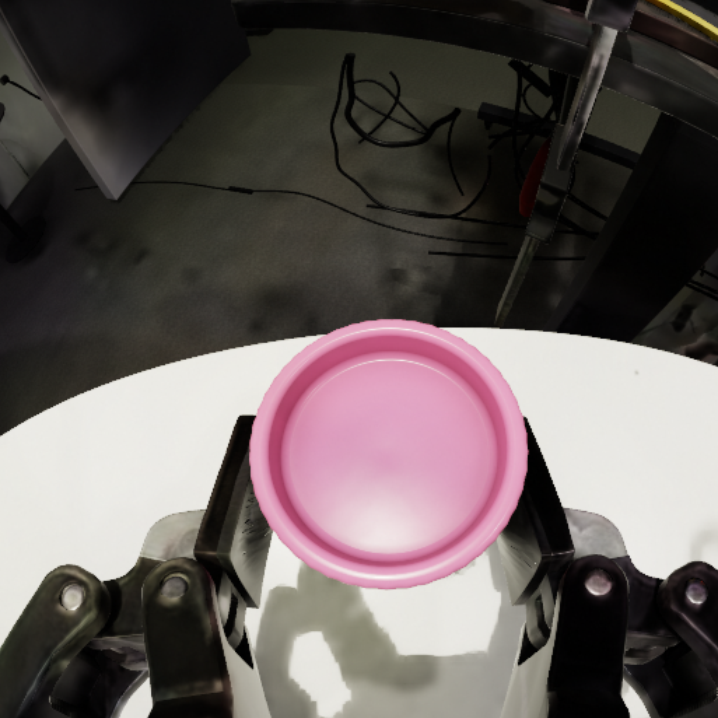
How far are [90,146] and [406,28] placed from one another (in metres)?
1.351

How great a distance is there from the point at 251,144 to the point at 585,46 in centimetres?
141.8

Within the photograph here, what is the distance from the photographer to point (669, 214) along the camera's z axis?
23.6 cm

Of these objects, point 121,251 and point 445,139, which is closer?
point 121,251

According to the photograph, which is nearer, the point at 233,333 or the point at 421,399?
the point at 421,399

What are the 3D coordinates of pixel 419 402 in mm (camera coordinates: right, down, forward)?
(12, 9, 83)

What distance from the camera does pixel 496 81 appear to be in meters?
1.398

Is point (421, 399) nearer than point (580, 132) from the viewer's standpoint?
Yes

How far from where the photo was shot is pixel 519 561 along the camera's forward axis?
0.228 ft

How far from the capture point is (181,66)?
4.115ft

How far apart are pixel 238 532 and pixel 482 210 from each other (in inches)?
47.08

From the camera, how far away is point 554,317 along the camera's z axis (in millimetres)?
453

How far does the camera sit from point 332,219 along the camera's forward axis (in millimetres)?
1138

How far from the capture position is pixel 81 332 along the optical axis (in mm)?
1066

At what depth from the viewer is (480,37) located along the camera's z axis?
0.136 metres

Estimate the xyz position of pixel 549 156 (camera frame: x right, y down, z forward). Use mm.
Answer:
(83, -90, 160)

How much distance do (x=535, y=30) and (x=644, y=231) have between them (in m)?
0.204

